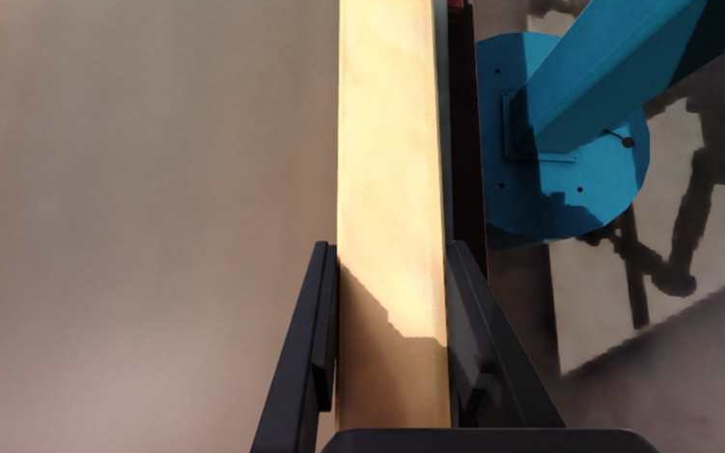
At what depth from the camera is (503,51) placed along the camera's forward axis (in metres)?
0.802

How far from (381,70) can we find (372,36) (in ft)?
0.044

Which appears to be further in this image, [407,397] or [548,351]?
[548,351]

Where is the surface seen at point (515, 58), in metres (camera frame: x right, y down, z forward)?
(0.398, -0.437, 0.798)

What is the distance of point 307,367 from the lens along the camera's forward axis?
0.063 meters

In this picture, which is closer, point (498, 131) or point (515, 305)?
point (498, 131)

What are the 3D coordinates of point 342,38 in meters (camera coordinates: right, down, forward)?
(-0.007, -0.065, 0.106)

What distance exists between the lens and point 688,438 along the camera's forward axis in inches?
35.09

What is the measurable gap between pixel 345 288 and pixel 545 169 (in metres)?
0.804

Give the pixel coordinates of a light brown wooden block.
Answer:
(386, 29)

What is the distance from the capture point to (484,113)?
2.520ft

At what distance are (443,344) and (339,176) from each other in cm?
6.0

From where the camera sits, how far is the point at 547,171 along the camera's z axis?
739 millimetres

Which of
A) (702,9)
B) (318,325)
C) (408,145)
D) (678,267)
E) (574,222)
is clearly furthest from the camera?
(678,267)

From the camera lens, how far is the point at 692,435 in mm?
893

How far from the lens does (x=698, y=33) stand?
0.387 metres

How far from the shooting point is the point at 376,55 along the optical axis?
4.12 inches

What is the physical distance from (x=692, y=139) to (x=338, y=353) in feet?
5.117
